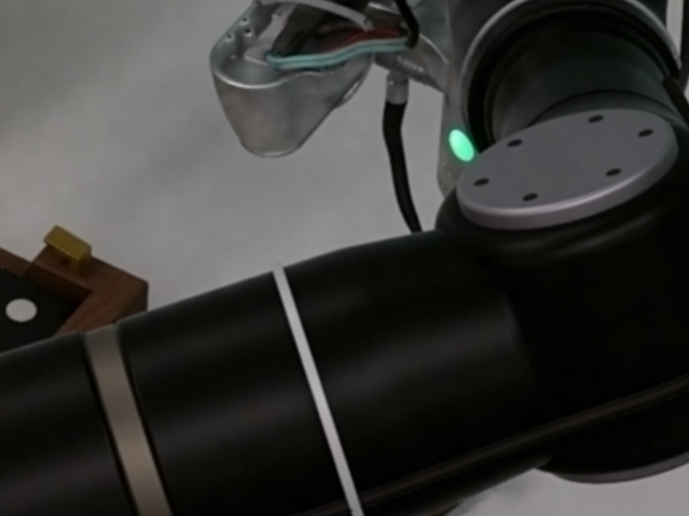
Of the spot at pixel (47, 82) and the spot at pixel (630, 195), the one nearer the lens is the spot at pixel (630, 195).
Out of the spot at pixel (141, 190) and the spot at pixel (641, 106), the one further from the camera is the spot at pixel (141, 190).
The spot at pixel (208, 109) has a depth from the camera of 2.33 m.
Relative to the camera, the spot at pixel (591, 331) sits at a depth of 1.53 m.
